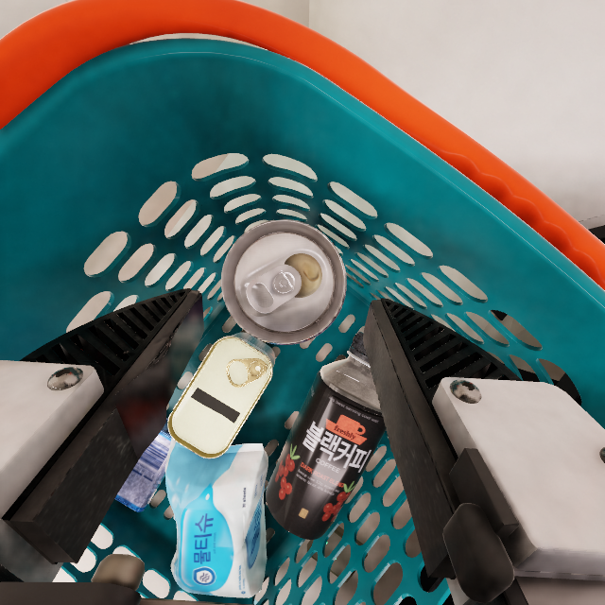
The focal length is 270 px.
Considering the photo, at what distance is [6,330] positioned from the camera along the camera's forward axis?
9.9 centimetres

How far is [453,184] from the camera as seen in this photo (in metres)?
0.086

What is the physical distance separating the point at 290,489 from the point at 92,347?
18.9 cm

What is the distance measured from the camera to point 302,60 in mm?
85

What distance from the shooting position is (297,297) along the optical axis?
11.9 cm

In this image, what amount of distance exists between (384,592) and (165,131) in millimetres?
424

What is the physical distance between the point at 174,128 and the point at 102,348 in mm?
81

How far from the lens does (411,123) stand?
0.090 metres

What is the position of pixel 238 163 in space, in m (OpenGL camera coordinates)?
(-0.065, 0.142, -0.272)

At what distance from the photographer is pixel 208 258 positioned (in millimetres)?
182

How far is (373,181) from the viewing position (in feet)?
0.352

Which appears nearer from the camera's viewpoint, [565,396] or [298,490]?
[565,396]

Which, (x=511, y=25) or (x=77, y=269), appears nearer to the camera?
(x=77, y=269)

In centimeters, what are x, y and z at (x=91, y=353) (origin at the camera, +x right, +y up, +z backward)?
(-7.2, -1.7, -9.1)

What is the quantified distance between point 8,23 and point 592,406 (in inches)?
11.15

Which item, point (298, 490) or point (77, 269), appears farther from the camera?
point (298, 490)

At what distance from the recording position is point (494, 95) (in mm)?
201
